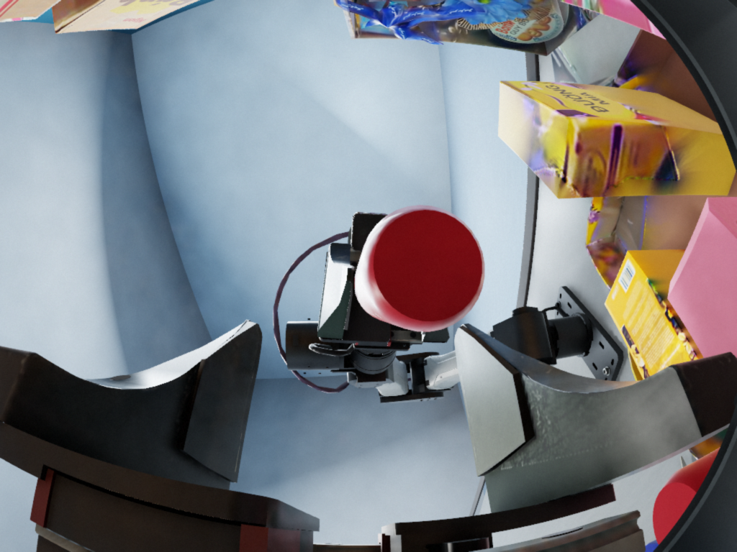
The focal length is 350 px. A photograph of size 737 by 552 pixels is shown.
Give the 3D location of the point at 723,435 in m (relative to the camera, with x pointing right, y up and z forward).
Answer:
(0.279, -0.125, 0.155)

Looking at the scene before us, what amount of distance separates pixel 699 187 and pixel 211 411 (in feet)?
0.98

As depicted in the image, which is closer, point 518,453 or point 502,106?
point 518,453

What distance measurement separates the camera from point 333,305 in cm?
26.5

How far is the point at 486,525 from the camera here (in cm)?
6.4

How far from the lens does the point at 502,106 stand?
0.23m

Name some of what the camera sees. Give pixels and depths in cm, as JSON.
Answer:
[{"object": "yellow box", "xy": [547, 118], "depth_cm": 16.7}, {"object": "red cylinder", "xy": [446, 277], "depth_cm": 14.8}]

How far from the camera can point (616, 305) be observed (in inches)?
9.55

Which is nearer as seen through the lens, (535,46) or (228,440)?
(228,440)

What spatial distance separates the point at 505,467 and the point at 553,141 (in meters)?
0.16

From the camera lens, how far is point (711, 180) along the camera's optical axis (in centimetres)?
15.5

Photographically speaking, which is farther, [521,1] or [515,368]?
[521,1]

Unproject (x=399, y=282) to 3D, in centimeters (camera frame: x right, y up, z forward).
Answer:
(1.3, -0.3, 14.6)

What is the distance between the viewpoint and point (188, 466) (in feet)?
0.26

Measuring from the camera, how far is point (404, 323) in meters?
0.15

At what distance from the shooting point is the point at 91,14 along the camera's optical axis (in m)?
0.28

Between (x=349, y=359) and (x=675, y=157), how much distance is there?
1.246 feet

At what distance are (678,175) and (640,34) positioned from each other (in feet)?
0.45
